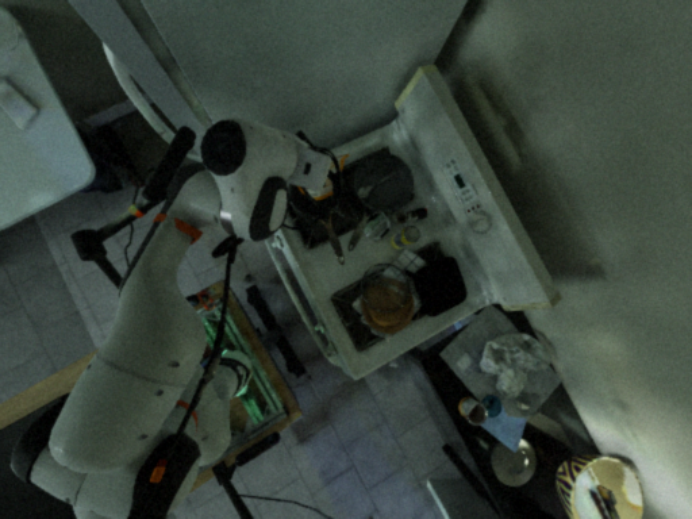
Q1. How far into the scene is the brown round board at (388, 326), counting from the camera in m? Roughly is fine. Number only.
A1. 0.93

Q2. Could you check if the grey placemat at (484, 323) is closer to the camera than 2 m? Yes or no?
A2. Yes

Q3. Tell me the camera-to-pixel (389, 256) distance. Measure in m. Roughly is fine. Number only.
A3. 1.01

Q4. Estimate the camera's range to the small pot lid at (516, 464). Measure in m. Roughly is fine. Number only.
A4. 1.12

